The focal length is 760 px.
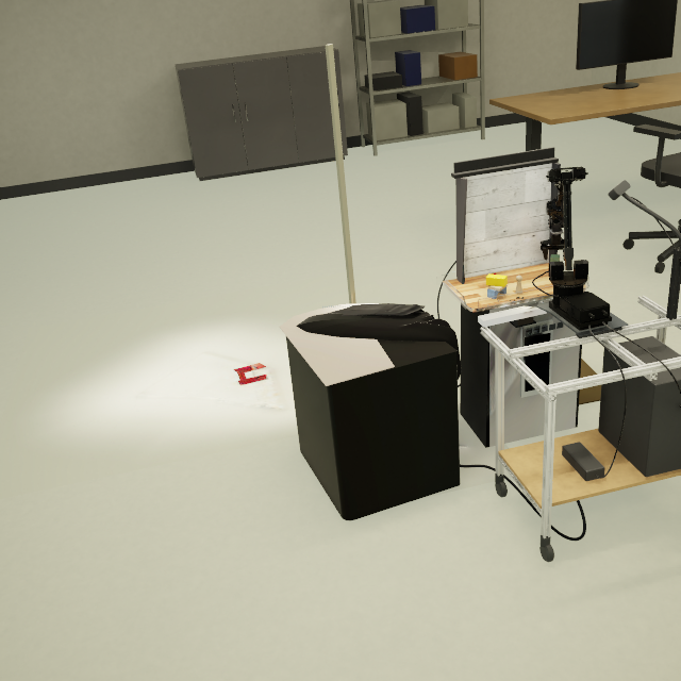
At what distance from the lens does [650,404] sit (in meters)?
2.024

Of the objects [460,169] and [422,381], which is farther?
[460,169]

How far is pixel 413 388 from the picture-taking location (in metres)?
2.221

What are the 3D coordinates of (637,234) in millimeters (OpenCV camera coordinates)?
(1586, -565, 4048)

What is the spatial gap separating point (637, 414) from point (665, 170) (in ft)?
6.752

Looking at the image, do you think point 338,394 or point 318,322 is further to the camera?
point 318,322

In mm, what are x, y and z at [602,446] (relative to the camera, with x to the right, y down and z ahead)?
(785, 317, 2272)

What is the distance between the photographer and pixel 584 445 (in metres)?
2.285

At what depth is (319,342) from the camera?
2.353 m

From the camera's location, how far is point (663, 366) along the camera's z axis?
1.926 meters

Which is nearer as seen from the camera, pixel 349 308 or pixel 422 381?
pixel 422 381

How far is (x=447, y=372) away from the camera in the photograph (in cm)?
224.3

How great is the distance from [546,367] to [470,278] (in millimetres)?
389

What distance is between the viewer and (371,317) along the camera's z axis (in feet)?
7.906

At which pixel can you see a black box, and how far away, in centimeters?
(392,448), 228.0 centimeters

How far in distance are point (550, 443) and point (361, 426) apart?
544 millimetres

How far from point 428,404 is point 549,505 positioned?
1.486 ft

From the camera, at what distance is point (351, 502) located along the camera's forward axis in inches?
90.83

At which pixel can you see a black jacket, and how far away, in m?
(339, 321), 2.408 m
